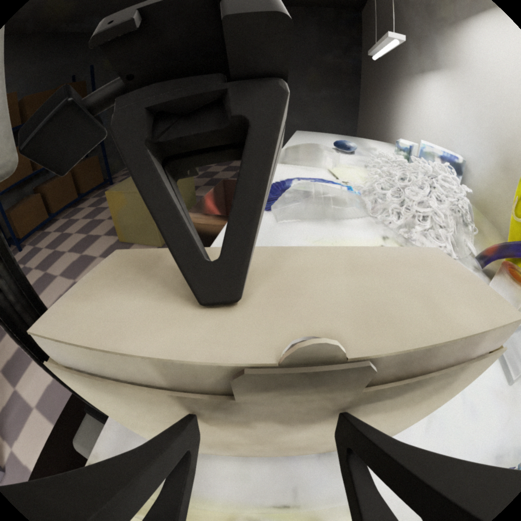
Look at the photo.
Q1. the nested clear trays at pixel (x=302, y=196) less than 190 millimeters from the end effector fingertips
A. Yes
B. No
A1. B

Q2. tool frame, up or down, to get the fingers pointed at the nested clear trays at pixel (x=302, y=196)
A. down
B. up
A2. B

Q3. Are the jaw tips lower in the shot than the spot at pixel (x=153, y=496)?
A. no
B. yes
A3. A

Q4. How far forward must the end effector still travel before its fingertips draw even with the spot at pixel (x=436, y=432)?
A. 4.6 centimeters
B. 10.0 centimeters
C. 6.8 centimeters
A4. C

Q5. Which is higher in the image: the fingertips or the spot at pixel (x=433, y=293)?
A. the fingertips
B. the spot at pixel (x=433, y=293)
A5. B

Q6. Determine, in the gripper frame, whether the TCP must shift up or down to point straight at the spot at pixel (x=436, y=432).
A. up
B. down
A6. B

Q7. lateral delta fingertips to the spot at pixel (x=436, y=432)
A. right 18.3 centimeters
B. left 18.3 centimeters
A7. A

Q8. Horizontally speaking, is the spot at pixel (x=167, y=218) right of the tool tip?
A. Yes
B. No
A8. B

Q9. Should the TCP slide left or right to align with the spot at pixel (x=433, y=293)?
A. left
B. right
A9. B

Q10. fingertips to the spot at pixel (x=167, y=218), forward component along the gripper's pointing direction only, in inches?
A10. 0.3 inches

